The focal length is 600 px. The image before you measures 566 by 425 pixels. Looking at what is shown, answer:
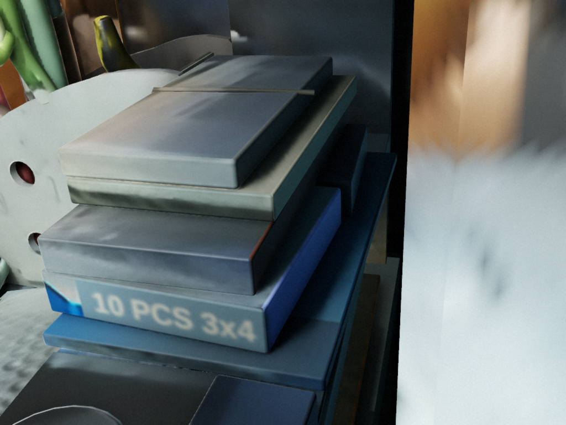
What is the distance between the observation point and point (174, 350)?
0.584ft

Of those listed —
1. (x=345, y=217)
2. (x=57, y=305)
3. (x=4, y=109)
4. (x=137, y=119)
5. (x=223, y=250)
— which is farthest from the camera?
(x=4, y=109)

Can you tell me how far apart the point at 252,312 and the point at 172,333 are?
1.22 inches

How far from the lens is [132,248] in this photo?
17.7 cm

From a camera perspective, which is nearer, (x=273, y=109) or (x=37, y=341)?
(x=273, y=109)

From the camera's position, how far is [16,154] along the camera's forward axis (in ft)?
1.09

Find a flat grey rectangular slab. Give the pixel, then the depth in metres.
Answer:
(155, 237), 0.181 metres

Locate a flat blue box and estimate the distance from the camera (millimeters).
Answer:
(286,361), 171 millimeters

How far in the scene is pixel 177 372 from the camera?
17.6 centimetres

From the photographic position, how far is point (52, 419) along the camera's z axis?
135 millimetres

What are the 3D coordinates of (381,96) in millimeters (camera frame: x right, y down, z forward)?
(54, -64, 332)

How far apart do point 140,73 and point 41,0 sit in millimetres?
61

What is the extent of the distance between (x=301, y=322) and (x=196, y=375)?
0.04 meters

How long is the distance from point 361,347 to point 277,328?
5.56 inches

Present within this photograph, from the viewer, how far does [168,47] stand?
35.4 cm

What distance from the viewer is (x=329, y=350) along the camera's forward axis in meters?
0.17

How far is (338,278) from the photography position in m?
0.21

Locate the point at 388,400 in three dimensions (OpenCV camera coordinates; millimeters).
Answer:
(77, 136, 435)

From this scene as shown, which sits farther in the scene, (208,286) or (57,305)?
(57,305)

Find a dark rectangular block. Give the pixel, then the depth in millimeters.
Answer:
(352, 141), 278 millimeters
